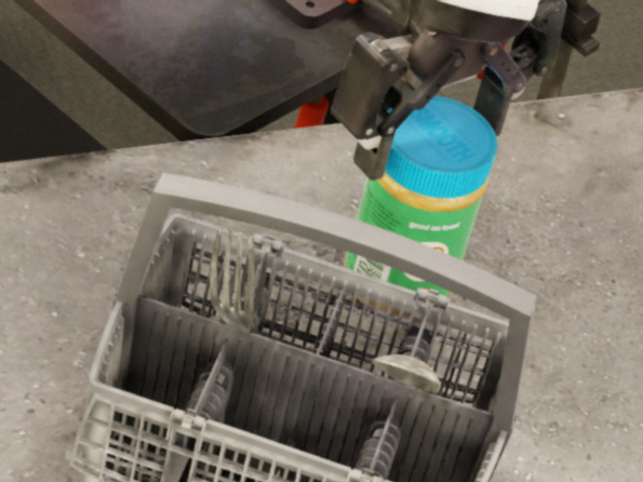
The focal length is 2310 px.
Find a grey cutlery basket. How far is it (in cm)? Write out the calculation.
Position in the image: (155, 351)
Endpoints: (105, 330), (496, 466)
Size in pixels = sqrt((496 - 105)**2 + (466 - 330)**2) = 414 px
Real size ~ 22.8 cm
Depth = focal length * real size / size in pixels = 2310 * 22.8 / 414 = 127.2 cm
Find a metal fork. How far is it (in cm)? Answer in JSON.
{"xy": [241, 319], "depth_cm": 124.3}
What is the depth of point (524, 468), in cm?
140.4
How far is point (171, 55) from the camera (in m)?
1.614
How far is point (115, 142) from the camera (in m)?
2.982
